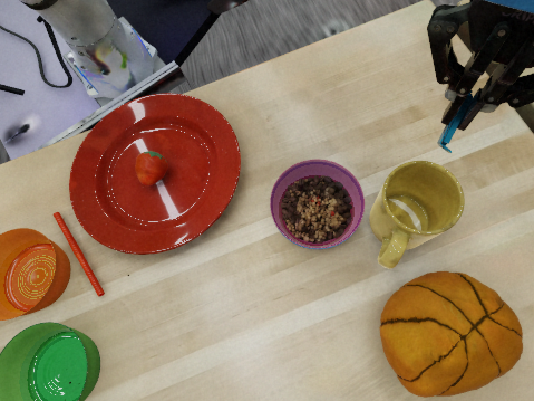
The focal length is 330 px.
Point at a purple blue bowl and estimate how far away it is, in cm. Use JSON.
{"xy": [349, 179], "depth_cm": 44.2}
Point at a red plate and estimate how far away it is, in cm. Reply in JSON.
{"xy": [114, 189], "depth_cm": 51.3}
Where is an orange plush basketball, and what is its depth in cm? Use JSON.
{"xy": [473, 343], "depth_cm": 31.0}
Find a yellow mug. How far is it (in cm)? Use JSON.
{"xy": [406, 199], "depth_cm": 46.4}
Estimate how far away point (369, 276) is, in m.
0.445
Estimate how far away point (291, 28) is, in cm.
178.5
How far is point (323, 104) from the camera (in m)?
0.533
